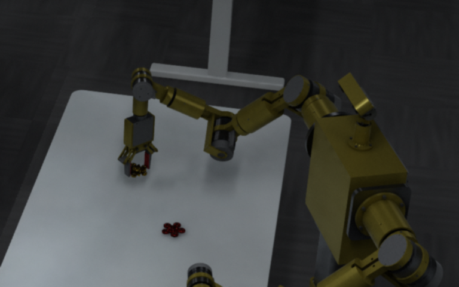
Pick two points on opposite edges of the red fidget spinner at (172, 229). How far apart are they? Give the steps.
True size: about 7.1 cm
Endpoints: (162, 229), (185, 229)
Apparent size = 185 - 162 = 23 px
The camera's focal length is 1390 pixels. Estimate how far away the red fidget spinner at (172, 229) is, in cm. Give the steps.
Distance from the camera = focal length * true size / apparent size = 1390 * 7.1 / 23 = 429.1 cm
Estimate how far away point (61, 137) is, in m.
4.781
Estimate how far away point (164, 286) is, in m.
4.145
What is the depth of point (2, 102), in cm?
631.2
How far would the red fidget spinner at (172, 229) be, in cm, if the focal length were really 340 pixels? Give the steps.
Distance from the camera = focal length * true size / apparent size = 340 * 7.1 / 23 = 105.0 cm
